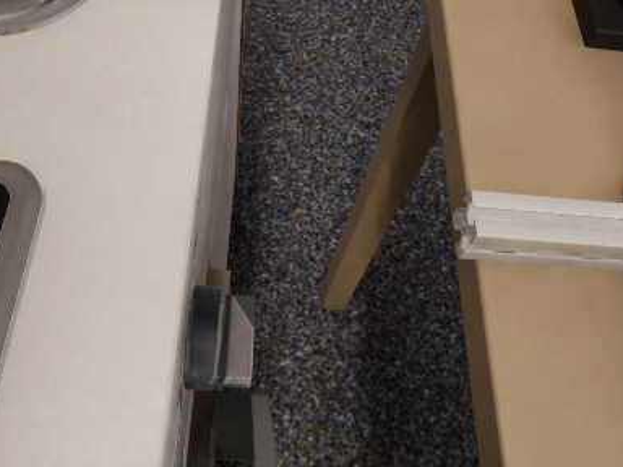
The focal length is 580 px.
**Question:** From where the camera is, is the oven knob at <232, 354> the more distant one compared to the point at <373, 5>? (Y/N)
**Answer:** N.

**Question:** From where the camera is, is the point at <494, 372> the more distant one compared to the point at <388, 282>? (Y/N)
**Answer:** N.

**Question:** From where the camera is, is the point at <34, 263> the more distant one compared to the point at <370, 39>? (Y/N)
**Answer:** N.

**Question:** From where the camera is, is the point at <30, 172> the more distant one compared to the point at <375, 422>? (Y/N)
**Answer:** N.

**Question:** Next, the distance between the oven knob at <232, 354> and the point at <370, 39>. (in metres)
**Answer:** Around 0.866 meters.

